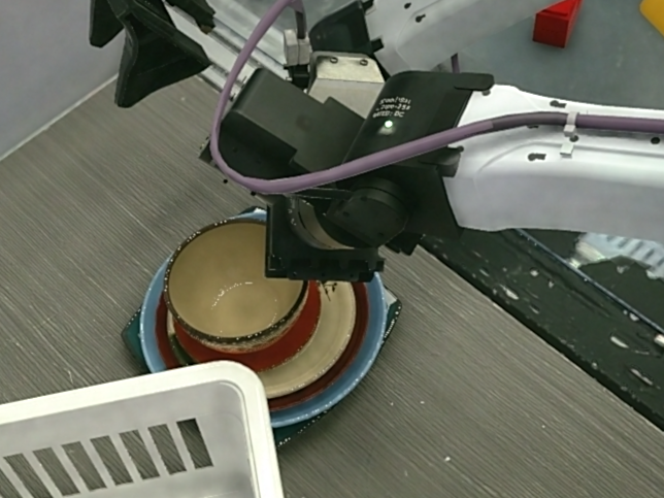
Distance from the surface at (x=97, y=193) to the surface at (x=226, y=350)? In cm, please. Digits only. 26.1
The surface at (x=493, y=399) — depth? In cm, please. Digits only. 80.2
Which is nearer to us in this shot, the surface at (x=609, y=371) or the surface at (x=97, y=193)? surface at (x=609, y=371)
